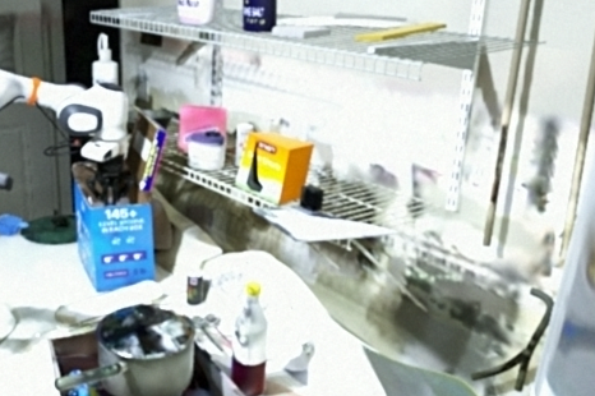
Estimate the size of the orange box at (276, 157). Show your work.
True size ≈ 16.8 cm
Opposite edges: (266, 199), (283, 135)
Size in pixels = √((283 − 266)² + (199 − 135)²) = 66 px
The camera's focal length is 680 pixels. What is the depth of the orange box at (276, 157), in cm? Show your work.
Depth = focal length × true size ÷ size in pixels = 680 × 16.8 ÷ 66 = 173.1 cm
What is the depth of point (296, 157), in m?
1.567
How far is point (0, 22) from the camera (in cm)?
315.5
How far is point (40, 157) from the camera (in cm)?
342.2
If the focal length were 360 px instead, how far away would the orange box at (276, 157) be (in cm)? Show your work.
Depth = focal length × true size ÷ size in pixels = 360 × 16.8 ÷ 66 = 91.6 cm
